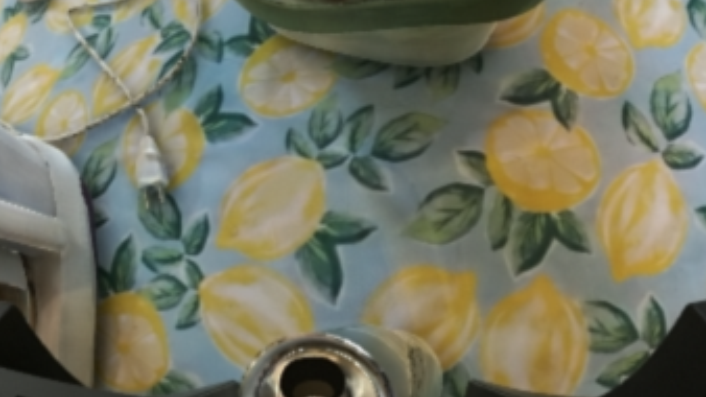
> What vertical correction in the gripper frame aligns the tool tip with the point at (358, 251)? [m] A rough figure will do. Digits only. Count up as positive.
-0.04
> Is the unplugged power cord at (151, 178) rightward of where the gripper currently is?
No
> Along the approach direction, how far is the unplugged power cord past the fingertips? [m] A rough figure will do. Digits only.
0.19
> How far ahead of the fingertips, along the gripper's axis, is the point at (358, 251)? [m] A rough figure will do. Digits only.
0.15
